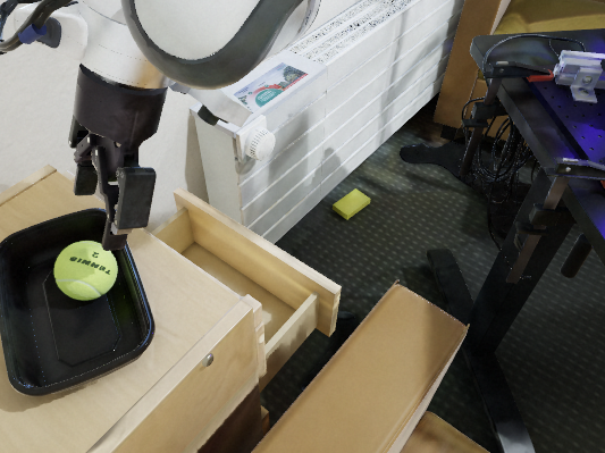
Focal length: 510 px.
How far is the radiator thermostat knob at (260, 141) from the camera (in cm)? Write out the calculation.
Real span ≈ 6.1 cm
Edges: (252, 157), (266, 130)
Span in the image = √((266 − 252)² + (157 − 130)²) = 30 px
Distance = focal length × real span ÷ span in the image = 510 × 6.1 ÷ 30 = 103.7 cm
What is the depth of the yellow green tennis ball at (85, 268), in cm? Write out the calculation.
Real span ≈ 6.7 cm
Edges: (85, 239), (85, 300)
Span in the image = 300 − 239 = 61 px
Distance = focal length × real span ÷ span in the image = 510 × 6.7 ÷ 61 = 56.0 cm
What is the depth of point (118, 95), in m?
0.42
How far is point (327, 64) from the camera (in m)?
1.15
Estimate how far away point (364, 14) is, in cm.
130.7
